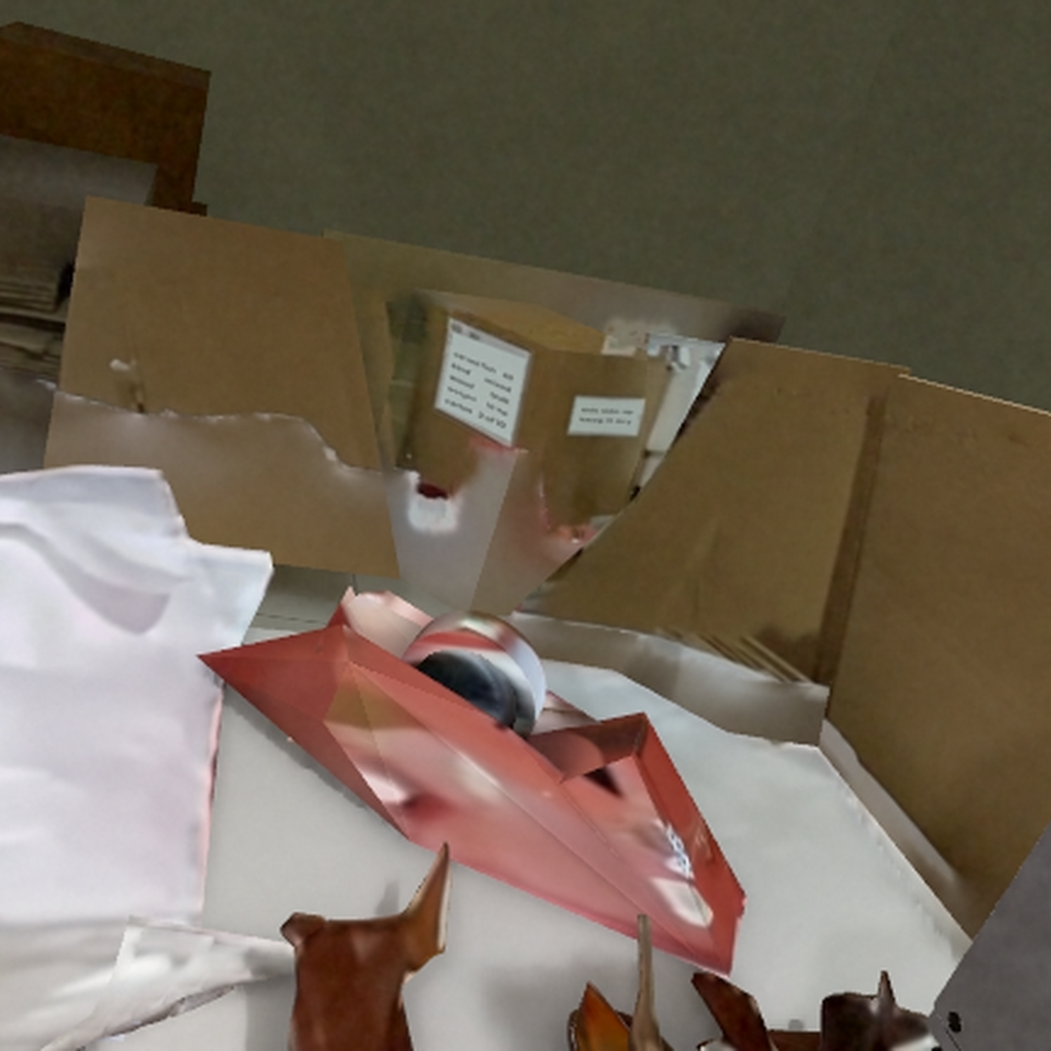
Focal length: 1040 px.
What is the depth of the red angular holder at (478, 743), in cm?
54.4
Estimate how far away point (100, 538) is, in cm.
69.5
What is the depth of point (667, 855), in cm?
51.8
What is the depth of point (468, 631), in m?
0.54
